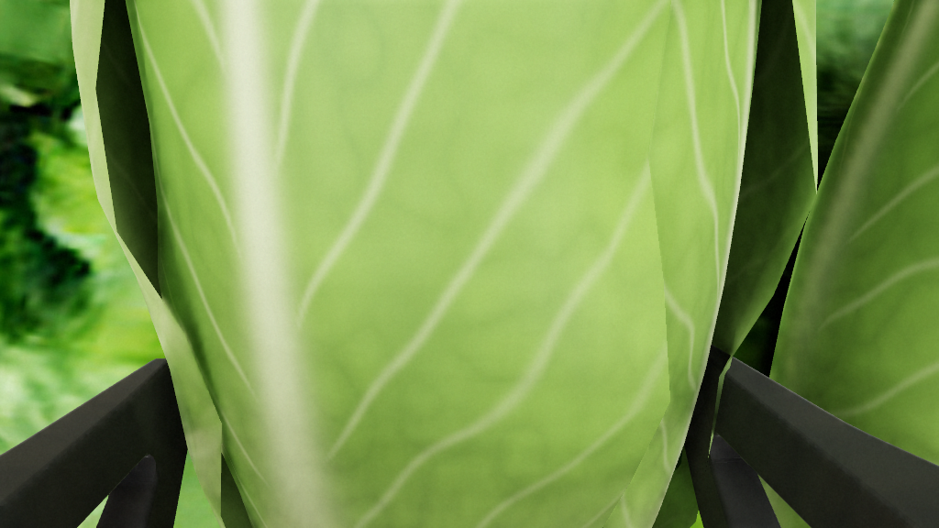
> Going 16 millimetres along the direction the fingers point: short of pixel (75, 271) still?
yep
> Going 96 millimetres along the direction the fingers point: short of pixel (10, 107) still?
nope
> Going 28 millimetres along the direction the fingers point: short of pixel (7, 440) still?
yep
> How far to the left or right of where the gripper is pointing is pixel (7, 440)? Write numbers in words.
one hundred twenty-four millimetres to the left
> Please say if pixel (10, 107) is on the left or right of the tool.
left
> Relative to the gripper, how far over to the left or right is pixel (75, 271)? Write numbers in words.
seventy-one millimetres to the left
